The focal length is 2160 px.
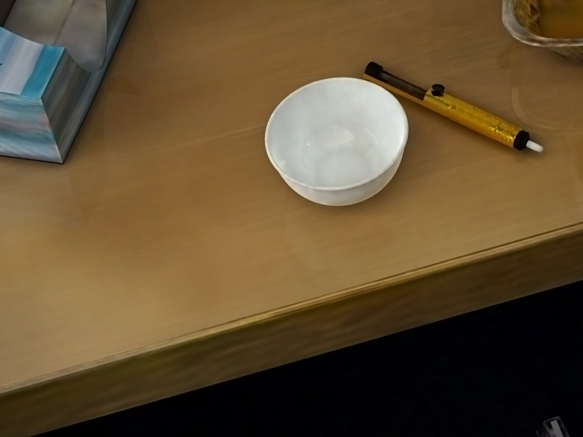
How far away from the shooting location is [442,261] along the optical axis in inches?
73.98

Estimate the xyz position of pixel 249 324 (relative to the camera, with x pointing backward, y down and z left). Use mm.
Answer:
(-1876, 92, 36)

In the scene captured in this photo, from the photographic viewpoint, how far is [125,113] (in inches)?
79.94

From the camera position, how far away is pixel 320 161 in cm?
195.0

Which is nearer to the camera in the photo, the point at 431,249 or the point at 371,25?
the point at 431,249

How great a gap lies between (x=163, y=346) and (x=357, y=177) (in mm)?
233

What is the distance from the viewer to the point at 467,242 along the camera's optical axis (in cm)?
188.8

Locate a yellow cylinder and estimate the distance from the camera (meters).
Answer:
(461,111), 1.954 meters

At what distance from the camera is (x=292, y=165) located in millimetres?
1936

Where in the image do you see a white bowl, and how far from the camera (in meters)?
(314, 135), 1.956 meters

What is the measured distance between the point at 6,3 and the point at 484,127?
495mm

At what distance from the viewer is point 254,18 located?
2082mm

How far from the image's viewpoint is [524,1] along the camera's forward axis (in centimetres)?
200.0

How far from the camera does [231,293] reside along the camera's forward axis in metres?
1.888

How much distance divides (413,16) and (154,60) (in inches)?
9.83

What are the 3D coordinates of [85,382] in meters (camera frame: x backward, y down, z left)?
(-1.882, 0.142, 0.179)

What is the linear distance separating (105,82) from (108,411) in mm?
330
